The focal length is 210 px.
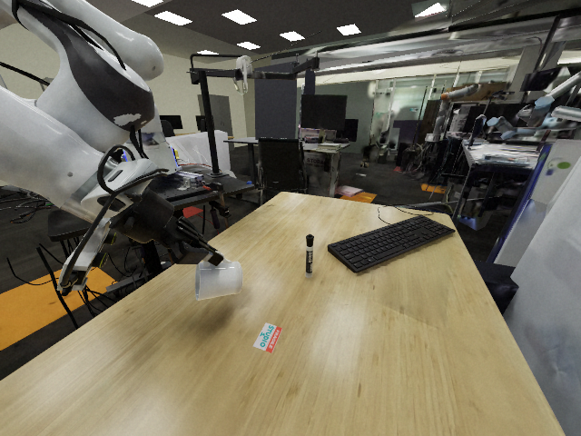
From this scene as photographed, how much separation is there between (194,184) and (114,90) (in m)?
0.527

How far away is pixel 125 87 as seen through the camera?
0.275 metres

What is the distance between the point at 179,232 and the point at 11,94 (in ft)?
0.744

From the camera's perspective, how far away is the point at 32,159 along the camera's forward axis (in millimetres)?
221

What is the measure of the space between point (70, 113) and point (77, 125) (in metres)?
0.014

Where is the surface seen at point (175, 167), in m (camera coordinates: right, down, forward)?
(-0.425, -0.187, 0.781)

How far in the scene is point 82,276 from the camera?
0.258 meters

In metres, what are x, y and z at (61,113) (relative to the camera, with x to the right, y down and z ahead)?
(-0.291, -0.132, 0.268)

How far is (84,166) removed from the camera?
249 millimetres

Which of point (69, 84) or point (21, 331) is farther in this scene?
point (21, 331)

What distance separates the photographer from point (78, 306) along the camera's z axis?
54.26 inches

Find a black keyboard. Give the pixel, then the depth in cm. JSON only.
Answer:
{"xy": [393, 242], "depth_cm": 64.6}

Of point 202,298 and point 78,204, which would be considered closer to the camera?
point 78,204

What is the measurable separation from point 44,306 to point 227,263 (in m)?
1.824

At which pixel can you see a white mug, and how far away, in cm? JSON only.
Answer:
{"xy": [206, 282], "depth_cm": 39.0}

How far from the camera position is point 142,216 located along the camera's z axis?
295mm

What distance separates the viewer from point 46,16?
0.828ft

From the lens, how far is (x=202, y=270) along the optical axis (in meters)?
0.397
